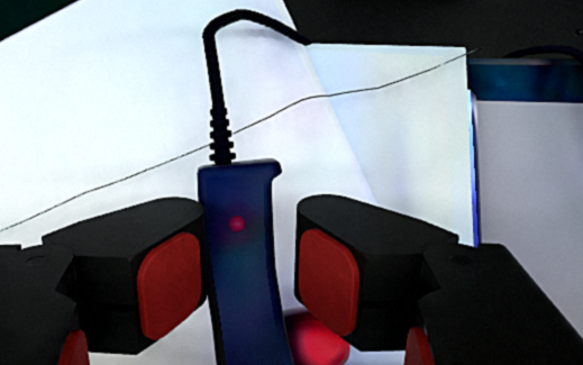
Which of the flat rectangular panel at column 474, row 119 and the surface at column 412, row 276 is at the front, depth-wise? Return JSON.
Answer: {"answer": "surface at column 412, row 276"}
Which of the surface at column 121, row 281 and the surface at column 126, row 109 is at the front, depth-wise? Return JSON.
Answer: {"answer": "surface at column 121, row 281"}
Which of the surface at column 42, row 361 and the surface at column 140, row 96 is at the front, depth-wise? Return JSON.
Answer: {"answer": "surface at column 42, row 361"}
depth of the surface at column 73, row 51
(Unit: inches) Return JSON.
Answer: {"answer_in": 11}
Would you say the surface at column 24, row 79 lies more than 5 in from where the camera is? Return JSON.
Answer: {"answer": true}
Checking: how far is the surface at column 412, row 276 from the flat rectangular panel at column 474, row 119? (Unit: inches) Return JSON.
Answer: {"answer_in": 7}
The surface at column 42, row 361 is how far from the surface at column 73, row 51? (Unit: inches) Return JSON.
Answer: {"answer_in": 8}
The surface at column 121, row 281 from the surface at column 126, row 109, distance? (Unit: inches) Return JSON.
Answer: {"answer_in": 6}
